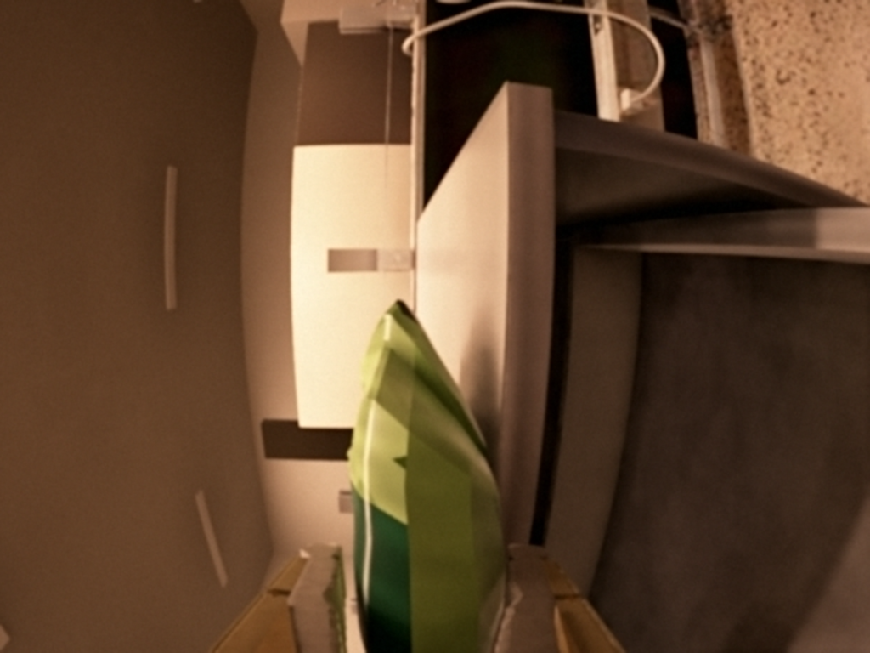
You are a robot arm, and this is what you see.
Measured along the approach axis, the fingertips are short of pixel (x=524, y=517) by 2.8 centimetres.
The end-effector-frame vertical offset from the gripper line to pixel (x=676, y=644) comes out to 22.6 centimetres down.
Relative to the end effector, pixel (x=676, y=644) falls on the right.
From the hand camera's perspective, pixel (x=524, y=517) is offset from the gripper centerline by 1.0 centimetres up.
Measured sideways from the fingers, the position of pixel (x=679, y=434) is 24.0 centimetres right.
Pixel (x=676, y=644) lies ahead of the gripper tips, along the gripper axis, by 13.1 centimetres.
To be in line with pixel (x=524, y=517), the fingertips should slide 4.5 centimetres right.
